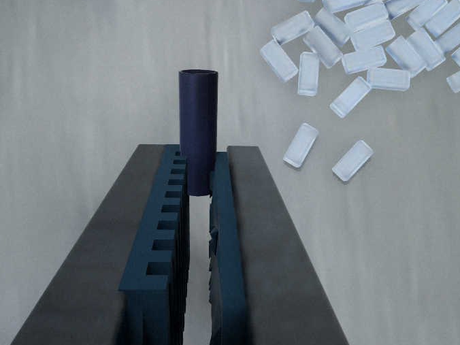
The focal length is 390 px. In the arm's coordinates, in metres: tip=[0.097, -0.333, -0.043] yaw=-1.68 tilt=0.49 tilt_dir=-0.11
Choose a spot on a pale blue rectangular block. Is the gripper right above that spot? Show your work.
Pale blue rectangular block: at (299, 27)
Going straight down, the gripper lands at: (201, 209)
Offset right in the picture ≈ 0.029 m
Offset up in the picture ≈ 0.056 m
Picture right, in the arm's axes = (cos(yaw), sin(yaw)) = (cos(-1.68), sin(-1.68)) = (-0.109, -0.994)
Picture up, in the arm's axes = (-sin(yaw), cos(yaw)) = (0.994, -0.109)
Move = offset right · picture right + offset up · picture up = 0.029 · (-0.109, -0.994) + 0.056 · (0.994, -0.109) = (0.053, -0.035) m
Target = tip + move = (0.097, -0.333) + (0.053, -0.035) = (0.150, -0.368) m
Length of the move = √(0.053² + (-0.035)²) = 0.064 m
Lined up (within 0.02 m)? 0.064 ≥ 0.02, so no
